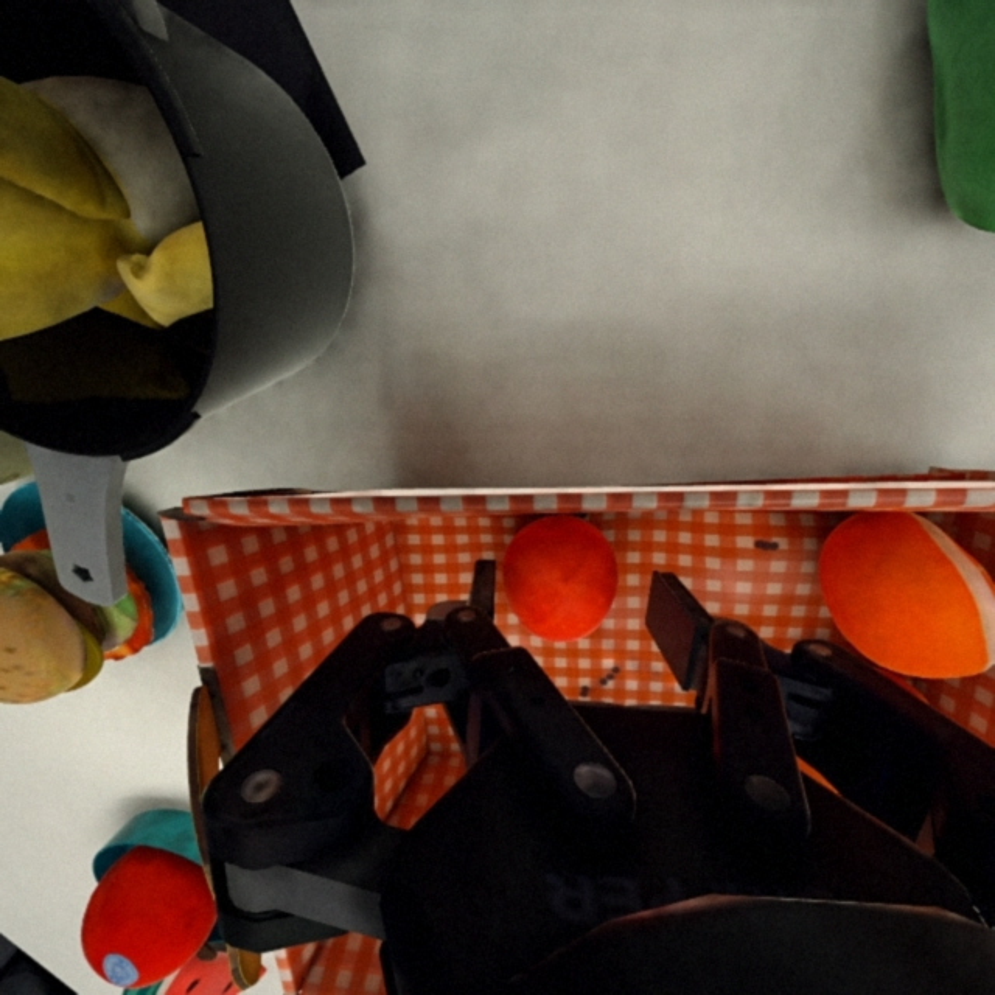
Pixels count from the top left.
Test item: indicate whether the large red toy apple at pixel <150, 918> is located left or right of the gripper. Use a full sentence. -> With respect to the fingers, the large red toy apple at pixel <150, 918> is located on the left.
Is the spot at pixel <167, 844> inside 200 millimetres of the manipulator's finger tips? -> No.
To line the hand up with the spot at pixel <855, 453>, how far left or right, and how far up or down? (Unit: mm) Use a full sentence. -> The alignment correction needed for the spot at pixel <855, 453> in the end effector's frame is 112 millimetres right and 44 millimetres up.
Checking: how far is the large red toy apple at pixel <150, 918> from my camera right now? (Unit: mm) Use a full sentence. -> The depth of the large red toy apple at pixel <150, 918> is 284 millimetres.
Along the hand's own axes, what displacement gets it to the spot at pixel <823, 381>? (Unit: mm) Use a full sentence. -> In the end effector's own frame, reaching the spot at pixel <823, 381> takes a move of 94 millimetres right, 71 millimetres up and 23 millimetres forward.
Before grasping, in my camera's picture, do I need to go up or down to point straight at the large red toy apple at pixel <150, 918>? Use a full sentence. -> In this camera frame, the fingers aim at the large red toy apple at pixel <150, 918> once they move down.
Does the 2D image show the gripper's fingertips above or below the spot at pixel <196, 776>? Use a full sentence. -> The gripper's fingertips appear above the spot at pixel <196, 776> in the 2D image.
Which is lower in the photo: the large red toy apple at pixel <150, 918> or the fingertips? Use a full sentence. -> In the photo, the large red toy apple at pixel <150, 918> appears lower than the fingertips.
